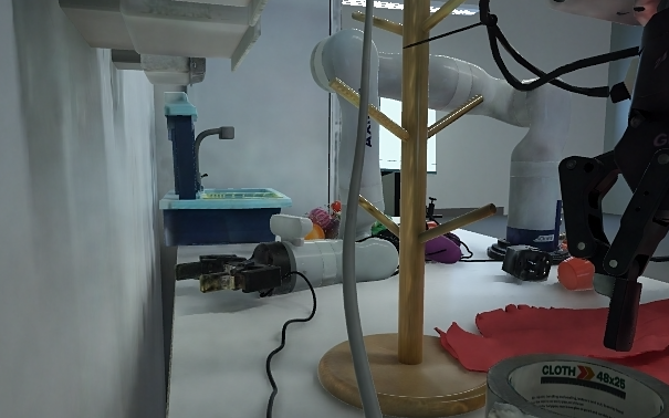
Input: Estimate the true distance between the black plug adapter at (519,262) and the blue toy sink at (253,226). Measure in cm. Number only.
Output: 61.0
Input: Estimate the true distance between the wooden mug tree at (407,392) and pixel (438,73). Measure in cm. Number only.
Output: 60.2
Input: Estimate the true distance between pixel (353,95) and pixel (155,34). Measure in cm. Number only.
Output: 15.6
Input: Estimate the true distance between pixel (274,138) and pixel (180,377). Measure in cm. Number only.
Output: 126.8
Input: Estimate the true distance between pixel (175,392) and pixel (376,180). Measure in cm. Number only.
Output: 48.3
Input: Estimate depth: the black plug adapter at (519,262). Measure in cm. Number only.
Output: 83.1
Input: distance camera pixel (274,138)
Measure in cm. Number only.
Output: 167.9
